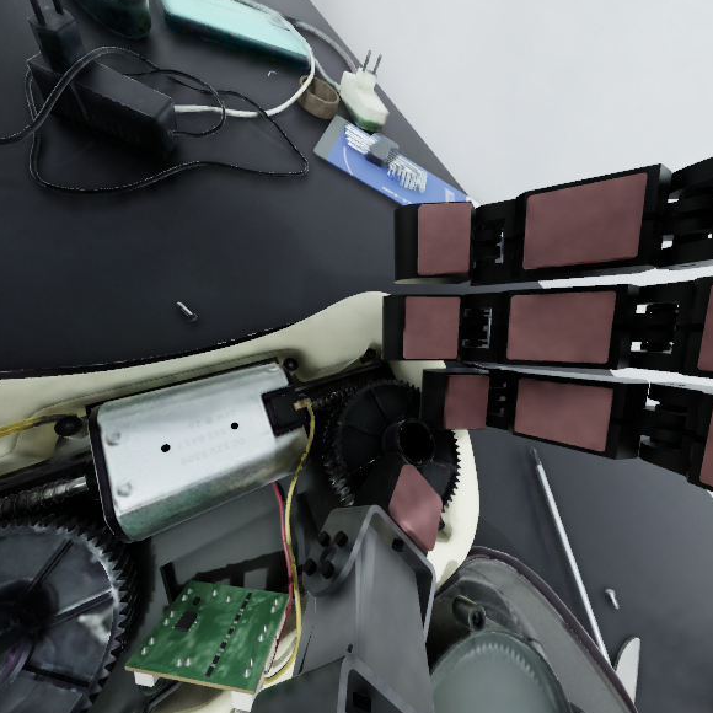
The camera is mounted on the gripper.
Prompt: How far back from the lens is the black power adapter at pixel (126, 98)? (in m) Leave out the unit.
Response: 0.198

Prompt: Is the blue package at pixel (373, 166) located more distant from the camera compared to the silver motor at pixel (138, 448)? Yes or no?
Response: yes

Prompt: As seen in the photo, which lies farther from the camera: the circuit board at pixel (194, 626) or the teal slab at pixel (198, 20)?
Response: teal slab

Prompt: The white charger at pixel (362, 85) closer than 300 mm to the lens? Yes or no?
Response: no

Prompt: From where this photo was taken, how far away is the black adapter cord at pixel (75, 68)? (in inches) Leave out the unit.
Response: 7.3

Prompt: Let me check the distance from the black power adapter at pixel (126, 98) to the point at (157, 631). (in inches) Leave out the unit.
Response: 12.1

